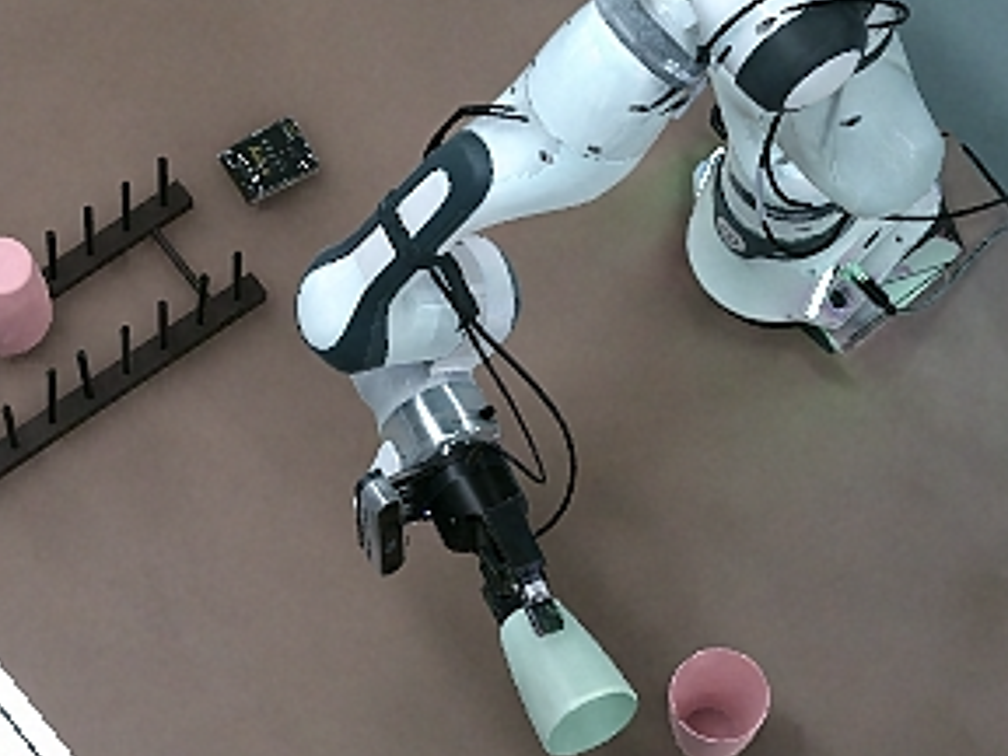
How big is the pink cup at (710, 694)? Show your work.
Physical size ≈ 9.0 cm
Opposite edges: (686, 658), (745, 746)
Size in pixels = √((745 − 686)² + (746 − 658)²) = 106 px
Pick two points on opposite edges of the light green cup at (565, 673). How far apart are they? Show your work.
Physical size ≈ 7.2 cm
Opposite edges: (521, 696), (605, 654)
Size in pixels = √((605 − 521)² + (696 − 654)²) = 94 px
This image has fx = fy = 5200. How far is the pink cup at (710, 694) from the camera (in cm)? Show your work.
Depth = focal length × physical size ÷ size in pixels = 5200 × 9.0 ÷ 106 = 441.5 cm
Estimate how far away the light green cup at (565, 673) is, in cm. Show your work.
Depth = focal length × physical size ÷ size in pixels = 5200 × 7.2 ÷ 94 = 398.3 cm
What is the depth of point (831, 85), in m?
3.829
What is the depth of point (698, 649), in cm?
438.0
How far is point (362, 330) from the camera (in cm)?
402.0
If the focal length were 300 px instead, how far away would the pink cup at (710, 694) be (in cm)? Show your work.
Depth = focal length × physical size ÷ size in pixels = 300 × 9.0 ÷ 106 = 25.5 cm
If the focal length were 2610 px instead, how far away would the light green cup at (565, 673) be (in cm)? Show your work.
Depth = focal length × physical size ÷ size in pixels = 2610 × 7.2 ÷ 94 = 199.9 cm
